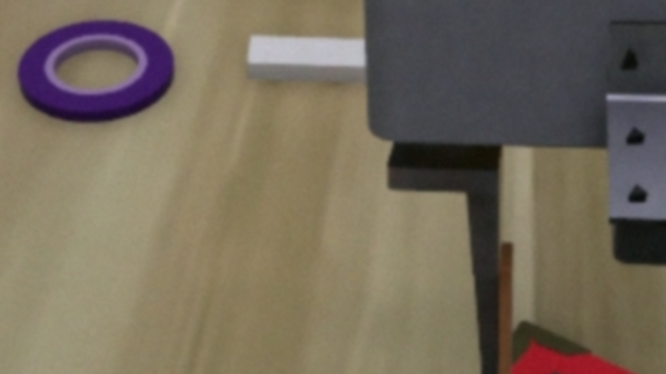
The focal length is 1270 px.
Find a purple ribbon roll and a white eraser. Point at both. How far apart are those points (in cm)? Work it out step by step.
Purple ribbon roll: pixel (38, 84), depth ~ 56.3 cm
White eraser: pixel (278, 51), depth ~ 57.5 cm
Gap across the image ~ 10.7 cm
Depth gap = 57.5 - 56.3 = 1.2 cm
Distance = sqrt(gap across the image**2 + depth gap**2) = sqrt(10.7**2 + 1.2**2) = 10.8 cm
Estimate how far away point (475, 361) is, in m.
0.446
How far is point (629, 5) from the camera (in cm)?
27.4
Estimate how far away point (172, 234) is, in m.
0.497
